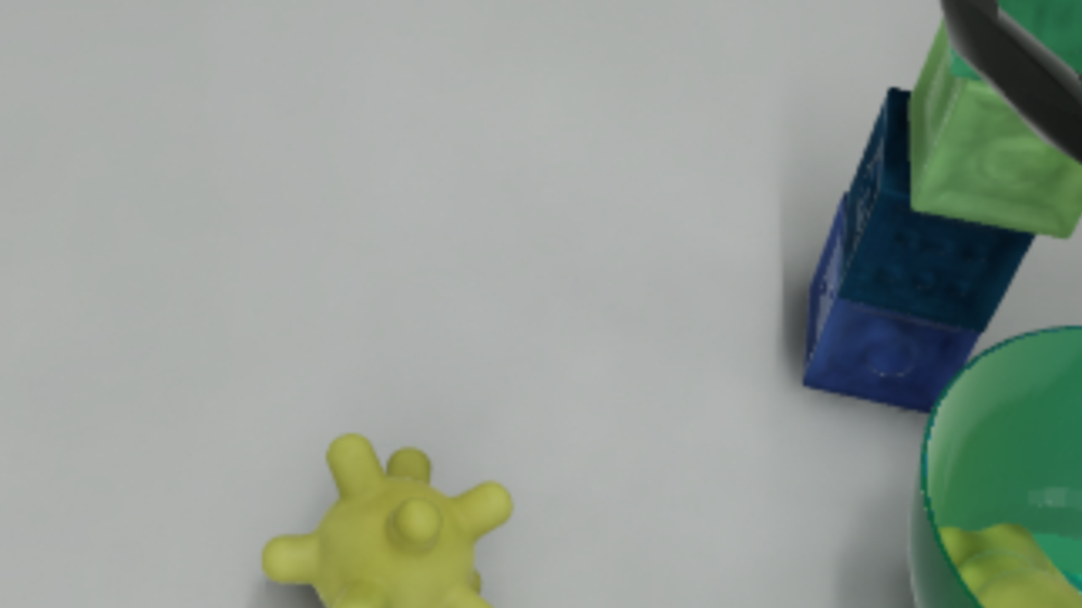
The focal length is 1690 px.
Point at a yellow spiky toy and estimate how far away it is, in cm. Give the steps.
Location: (421, 572)
Endpoints: (312, 532), (493, 607)
Span in pixels = √((493 − 312)² + (607 − 532)²) = 196 px
Actual span ≈ 5.8 cm
Depth = focal length × actual span ÷ span in pixels = 1690 × 5.8 ÷ 196 = 50.0 cm
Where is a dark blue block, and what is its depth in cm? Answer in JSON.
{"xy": [898, 243], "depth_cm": 56.6}
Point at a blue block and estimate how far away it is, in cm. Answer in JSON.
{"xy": [878, 374], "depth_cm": 62.2}
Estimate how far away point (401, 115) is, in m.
0.681
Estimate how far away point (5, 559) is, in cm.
52.6
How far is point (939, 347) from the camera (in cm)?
60.7
